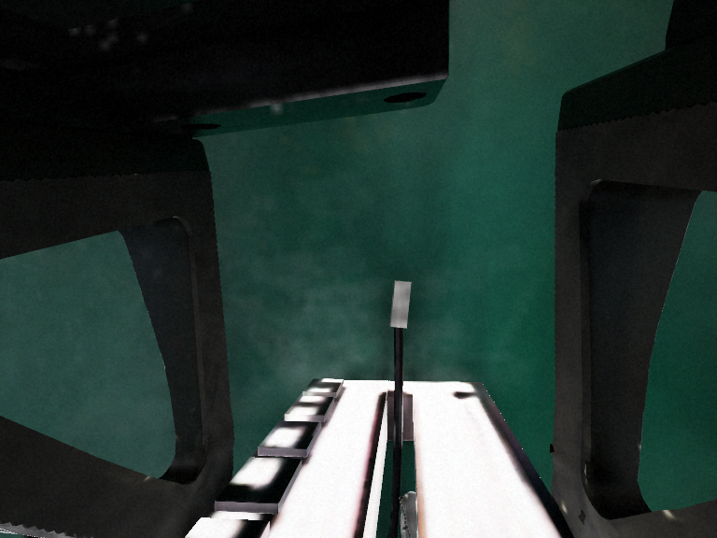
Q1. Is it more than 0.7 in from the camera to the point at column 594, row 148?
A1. yes

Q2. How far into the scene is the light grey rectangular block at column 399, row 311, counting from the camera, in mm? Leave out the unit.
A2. 102

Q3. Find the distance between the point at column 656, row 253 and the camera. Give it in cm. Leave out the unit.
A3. 4.3

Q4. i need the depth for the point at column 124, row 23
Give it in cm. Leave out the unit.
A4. 3.2

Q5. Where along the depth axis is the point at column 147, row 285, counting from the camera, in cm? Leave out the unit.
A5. 5.8

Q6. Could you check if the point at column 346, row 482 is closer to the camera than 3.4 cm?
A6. no

